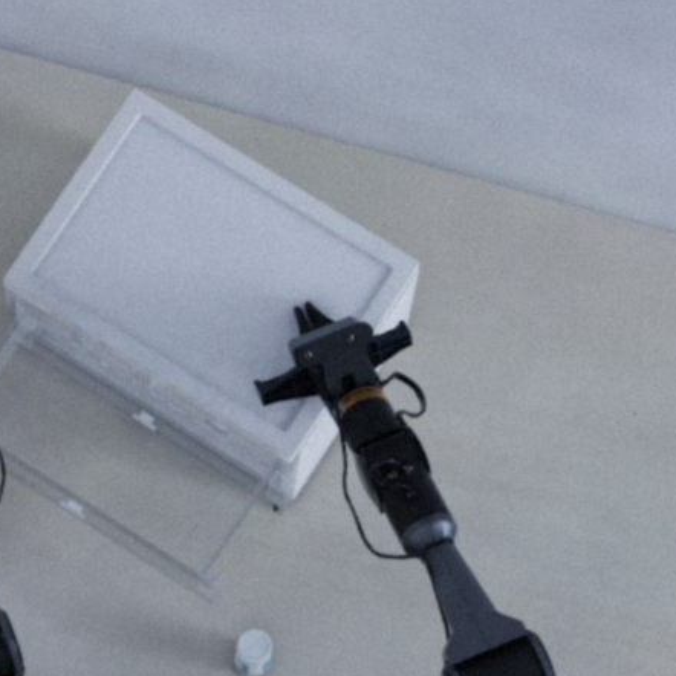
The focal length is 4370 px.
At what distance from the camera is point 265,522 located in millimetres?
4607

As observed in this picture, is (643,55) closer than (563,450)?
Yes

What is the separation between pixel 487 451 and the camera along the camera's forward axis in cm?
464.0

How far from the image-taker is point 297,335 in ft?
14.518

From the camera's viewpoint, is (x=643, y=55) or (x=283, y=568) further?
(x=283, y=568)

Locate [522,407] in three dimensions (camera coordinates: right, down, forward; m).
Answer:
(0.196, 0.074, 4.656)

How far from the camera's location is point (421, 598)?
15.066 ft

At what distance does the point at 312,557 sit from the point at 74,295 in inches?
15.89

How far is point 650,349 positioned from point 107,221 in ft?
2.061

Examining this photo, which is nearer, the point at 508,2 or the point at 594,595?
the point at 508,2

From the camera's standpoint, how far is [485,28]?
14.103 ft

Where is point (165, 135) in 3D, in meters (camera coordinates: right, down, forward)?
(-0.177, -0.208, 4.479)

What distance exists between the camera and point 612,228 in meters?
4.717

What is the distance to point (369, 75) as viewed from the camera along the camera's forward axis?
4.514 m

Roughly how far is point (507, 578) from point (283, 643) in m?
0.246

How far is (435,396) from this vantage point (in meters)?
4.654

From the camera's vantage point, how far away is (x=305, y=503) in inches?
181.69

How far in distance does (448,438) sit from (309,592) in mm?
225

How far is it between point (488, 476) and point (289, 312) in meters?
0.337

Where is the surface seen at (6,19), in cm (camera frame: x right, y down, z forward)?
(-35.3, -34.0, 465.0)

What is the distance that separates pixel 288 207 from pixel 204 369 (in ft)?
0.632
